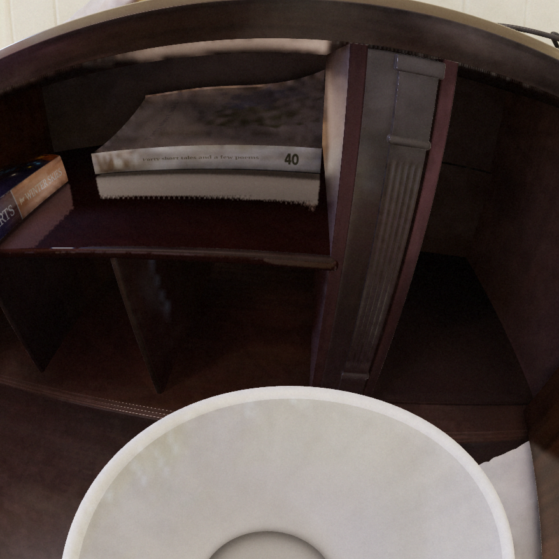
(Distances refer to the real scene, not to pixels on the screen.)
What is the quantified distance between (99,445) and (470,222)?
1.525ft

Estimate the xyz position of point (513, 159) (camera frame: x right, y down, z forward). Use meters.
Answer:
(0.253, -0.137, 0.308)

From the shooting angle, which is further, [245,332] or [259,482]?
[245,332]

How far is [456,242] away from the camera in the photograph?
1.370 ft

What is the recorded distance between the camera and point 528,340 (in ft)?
0.881

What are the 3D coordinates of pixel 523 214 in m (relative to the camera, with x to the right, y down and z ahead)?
(0.247, -0.072, 0.293)

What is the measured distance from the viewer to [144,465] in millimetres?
64

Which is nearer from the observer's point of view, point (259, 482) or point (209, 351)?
point (259, 482)

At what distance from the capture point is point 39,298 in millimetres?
256

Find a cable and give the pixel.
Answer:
[521,30]

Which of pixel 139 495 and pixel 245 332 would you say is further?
pixel 245 332

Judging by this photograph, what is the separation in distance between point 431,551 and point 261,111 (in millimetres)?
339

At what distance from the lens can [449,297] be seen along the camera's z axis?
0.356 m

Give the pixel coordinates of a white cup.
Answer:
(258, 528)

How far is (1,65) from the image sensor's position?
0.339 feet

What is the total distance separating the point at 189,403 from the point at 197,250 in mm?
133

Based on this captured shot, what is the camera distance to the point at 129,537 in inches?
2.36

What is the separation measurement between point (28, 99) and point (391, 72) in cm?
43.4

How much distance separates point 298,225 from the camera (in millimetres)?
196
